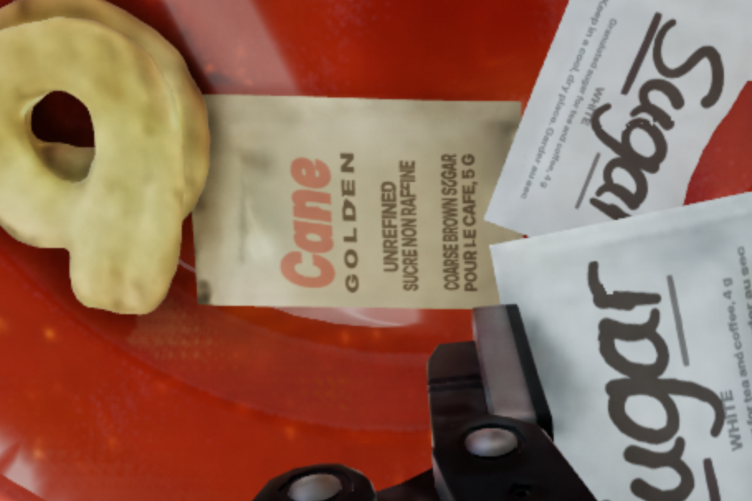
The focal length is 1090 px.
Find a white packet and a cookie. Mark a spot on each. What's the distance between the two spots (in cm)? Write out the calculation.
White packet: at (683, 73), depth ≈ 19.8 cm
Cookie: at (114, 58), depth ≈ 17.9 cm
Gap in the image plane ≈ 9.8 cm
Depth gap = 19.8 − 17.9 = 1.9 cm
Total distance = √(gap in the image plane² + depth gap²) = √(9.8² + 1.9²) = 10.0 cm
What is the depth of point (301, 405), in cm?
20.2
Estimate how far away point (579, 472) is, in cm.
15.1
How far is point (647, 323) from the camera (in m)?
0.15
